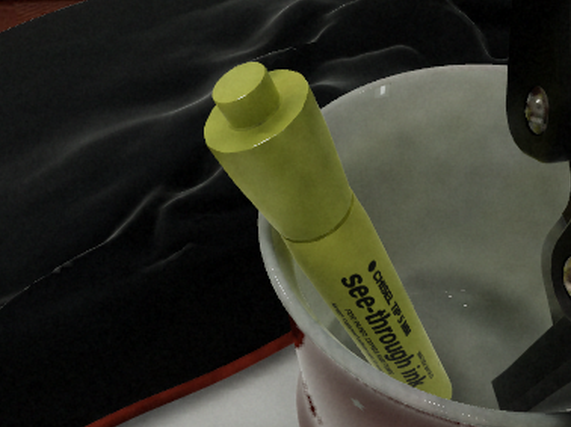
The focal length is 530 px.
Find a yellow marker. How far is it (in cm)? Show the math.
Pixel: (390, 340)
Edges: (345, 328), (405, 291)
Span in the image = sqrt((405 - 345)**2 + (328 - 291)**2) = 70 px
True span ~ 1.6 cm
Distance = focal length * true span / span in the image = 530 * 1.6 / 70 = 12.1 cm
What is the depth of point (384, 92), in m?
0.13
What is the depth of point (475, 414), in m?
0.08
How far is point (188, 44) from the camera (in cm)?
36.7
